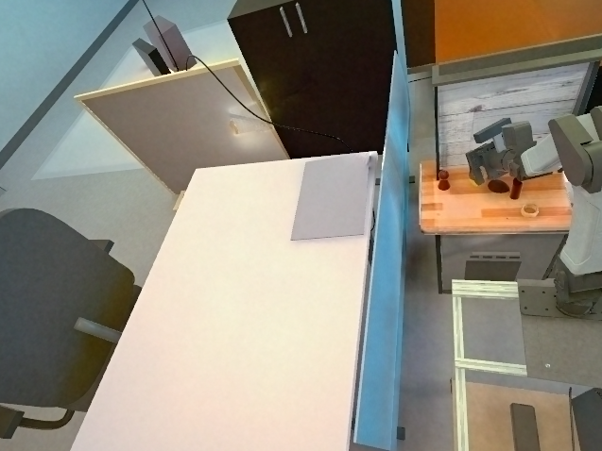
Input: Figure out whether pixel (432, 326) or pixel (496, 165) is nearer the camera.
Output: Pixel (496, 165)
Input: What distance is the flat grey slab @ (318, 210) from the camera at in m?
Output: ~1.015 m
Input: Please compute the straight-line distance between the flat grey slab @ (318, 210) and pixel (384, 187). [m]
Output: ~0.203 m
